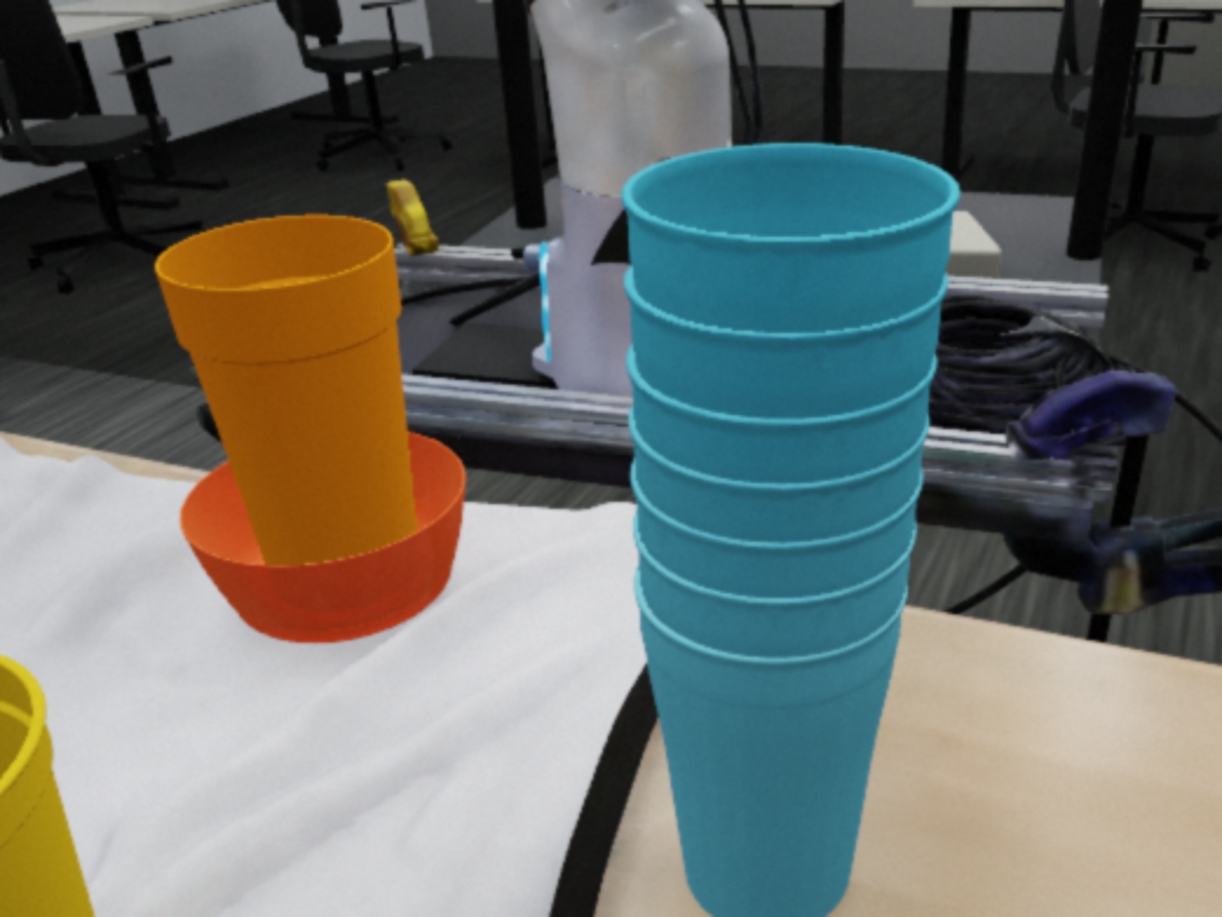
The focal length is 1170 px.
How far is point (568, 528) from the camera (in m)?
0.563
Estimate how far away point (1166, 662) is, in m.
0.471
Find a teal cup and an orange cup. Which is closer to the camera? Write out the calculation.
Teal cup: pixel (740, 571), depth ≈ 27.8 cm
Orange cup: pixel (273, 301), depth ≈ 42.0 cm
Compare the depths: 27.8 < 42.0
Closer to the camera: teal cup
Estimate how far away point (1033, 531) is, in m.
0.691
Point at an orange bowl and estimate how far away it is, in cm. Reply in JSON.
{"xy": [364, 606], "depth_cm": 48.0}
